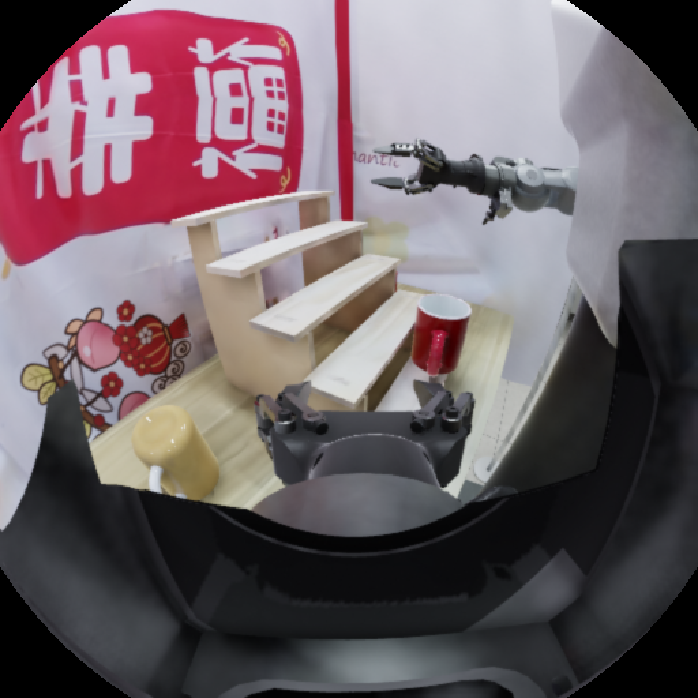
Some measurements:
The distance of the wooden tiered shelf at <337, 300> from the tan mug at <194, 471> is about 0.264m.
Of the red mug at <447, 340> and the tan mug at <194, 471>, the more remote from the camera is the red mug.
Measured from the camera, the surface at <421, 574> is 0.014m away.
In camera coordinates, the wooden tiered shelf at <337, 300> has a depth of 0.342m.
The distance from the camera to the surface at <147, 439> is 0.241m.
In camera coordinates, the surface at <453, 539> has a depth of 0.013m.
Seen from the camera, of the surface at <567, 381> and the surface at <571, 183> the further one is the surface at <571, 183>.
